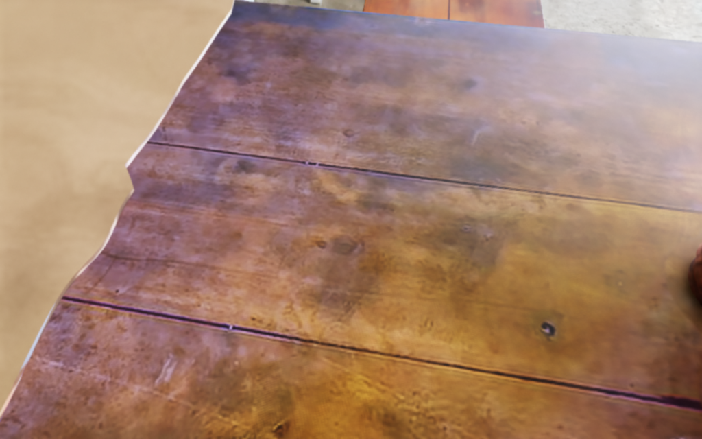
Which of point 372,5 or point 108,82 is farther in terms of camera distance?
point 372,5

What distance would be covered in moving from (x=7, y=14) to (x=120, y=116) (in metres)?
0.071

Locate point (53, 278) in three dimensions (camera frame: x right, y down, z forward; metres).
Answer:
(-0.100, 0.020, 0.156)

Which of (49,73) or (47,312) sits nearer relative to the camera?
(47,312)

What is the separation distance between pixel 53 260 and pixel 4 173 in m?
0.041

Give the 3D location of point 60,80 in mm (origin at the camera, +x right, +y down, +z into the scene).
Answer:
(-122, -58, 195)

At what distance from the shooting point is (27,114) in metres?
0.182

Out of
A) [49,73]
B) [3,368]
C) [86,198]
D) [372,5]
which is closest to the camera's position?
[3,368]

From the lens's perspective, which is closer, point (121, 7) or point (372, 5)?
point (121, 7)

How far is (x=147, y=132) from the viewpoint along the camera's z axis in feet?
0.642

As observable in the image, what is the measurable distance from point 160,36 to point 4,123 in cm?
7.8

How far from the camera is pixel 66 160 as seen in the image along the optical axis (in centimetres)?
17.8

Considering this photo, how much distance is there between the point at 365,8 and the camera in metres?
1.011

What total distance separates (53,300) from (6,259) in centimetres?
2.4

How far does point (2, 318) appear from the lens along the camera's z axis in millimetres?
148

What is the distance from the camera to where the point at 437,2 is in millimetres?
1023

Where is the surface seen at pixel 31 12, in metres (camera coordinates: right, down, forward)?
(-0.143, -0.092, 0.206)

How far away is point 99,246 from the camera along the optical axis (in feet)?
0.548

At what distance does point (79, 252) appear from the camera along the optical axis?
6.45 inches

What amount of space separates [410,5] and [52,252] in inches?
39.83

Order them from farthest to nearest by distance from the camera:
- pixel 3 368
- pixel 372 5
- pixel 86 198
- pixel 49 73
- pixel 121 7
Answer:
pixel 372 5, pixel 121 7, pixel 49 73, pixel 86 198, pixel 3 368

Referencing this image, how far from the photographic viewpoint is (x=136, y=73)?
8.19 inches
